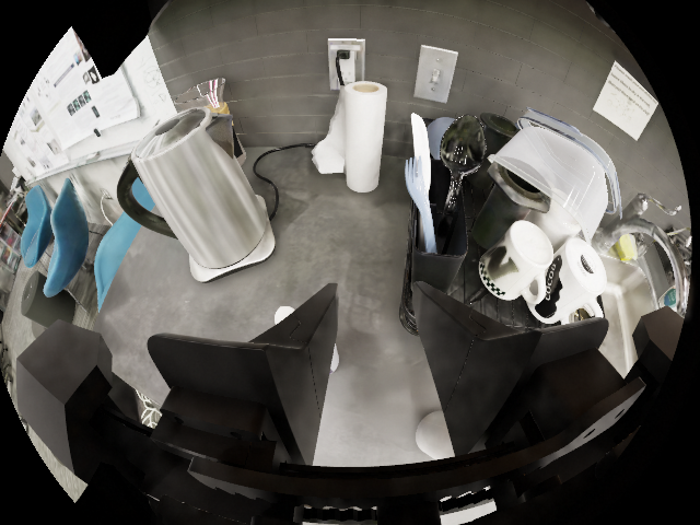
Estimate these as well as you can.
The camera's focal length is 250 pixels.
nearer the camera, the white paper towel roll at pixel (360, 125) or the clear plastic container at pixel (544, 148) ... the clear plastic container
the surface at (499, 348) depth from viewpoint ... 5 cm
camera depth of the silver electric kettle at pixel (190, 191) ... 25 cm
